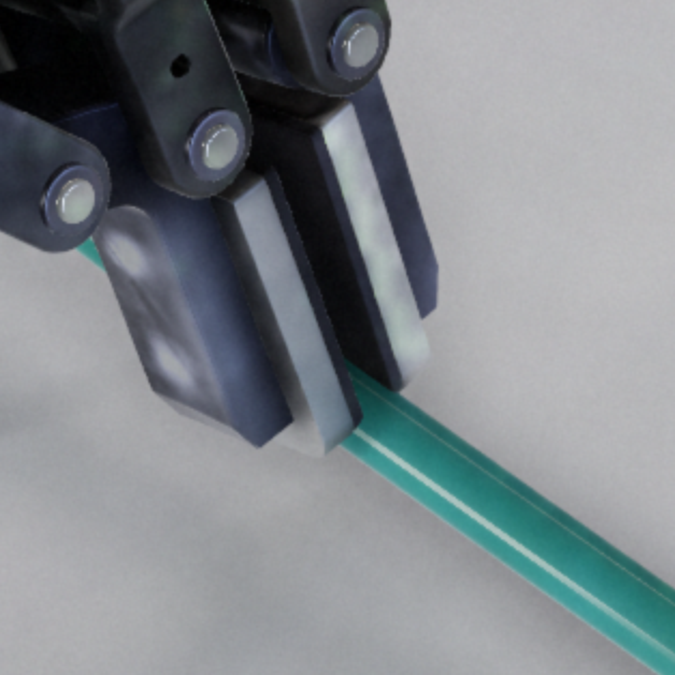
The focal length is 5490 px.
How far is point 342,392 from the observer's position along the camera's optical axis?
1.921 ft

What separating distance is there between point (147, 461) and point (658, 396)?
5.8 cm

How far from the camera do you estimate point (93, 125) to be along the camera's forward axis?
0.556 metres

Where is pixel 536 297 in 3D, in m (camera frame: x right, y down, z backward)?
(0.023, -0.005, -0.629)

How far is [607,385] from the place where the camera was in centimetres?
61.8

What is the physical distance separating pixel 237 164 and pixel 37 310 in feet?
0.237

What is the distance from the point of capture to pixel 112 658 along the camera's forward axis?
59.1 cm

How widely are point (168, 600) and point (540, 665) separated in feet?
0.136

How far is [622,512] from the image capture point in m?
0.604

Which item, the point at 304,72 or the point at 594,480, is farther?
the point at 594,480

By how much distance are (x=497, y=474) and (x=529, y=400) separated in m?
0.036

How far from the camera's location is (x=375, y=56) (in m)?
0.571

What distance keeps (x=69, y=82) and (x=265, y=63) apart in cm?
2.2

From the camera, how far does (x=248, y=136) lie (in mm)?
564

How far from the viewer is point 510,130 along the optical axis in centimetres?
64.9

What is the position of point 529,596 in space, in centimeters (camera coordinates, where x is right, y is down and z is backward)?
(2.1, 2.8, -59.6)

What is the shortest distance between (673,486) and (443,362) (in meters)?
0.032

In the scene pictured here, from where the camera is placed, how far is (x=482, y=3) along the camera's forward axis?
665mm

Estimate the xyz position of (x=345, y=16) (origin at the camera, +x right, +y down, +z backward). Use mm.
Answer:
(1, -33, -567)
